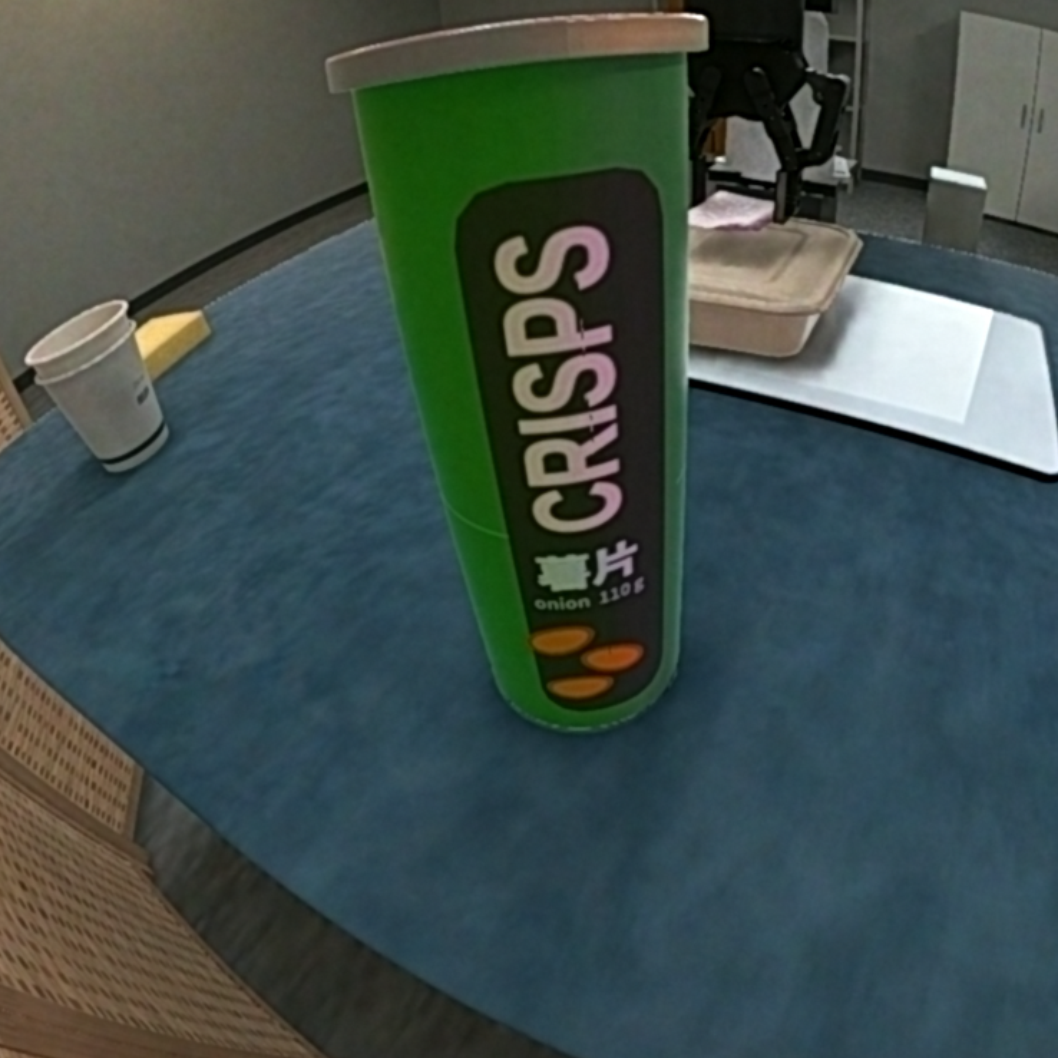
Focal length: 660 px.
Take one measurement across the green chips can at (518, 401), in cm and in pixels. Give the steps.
Physical span: about 6.3 cm
Edge pixels: (420, 413), (687, 383)
Span in pixels = sqrt((687 - 420)^2 + (413 - 383)^2) = 269 px
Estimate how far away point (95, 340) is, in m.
0.31
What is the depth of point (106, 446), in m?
0.35
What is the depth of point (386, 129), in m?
0.10
